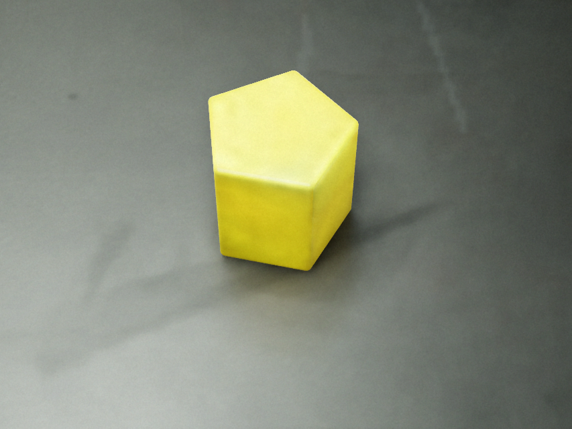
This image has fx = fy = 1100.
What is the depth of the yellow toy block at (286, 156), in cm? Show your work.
Real size ≈ 5.4 cm
Edge pixels: (280, 74), (295, 268)
Size in pixels = sqrt((295 - 280)^2 + (268 - 74)^2) = 195 px
Distance = focal length * real size / size in pixels = 1100 * 5.4 / 195 = 30.5 cm
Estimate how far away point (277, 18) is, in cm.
36.7
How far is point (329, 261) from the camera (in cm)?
31.0
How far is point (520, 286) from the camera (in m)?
0.305
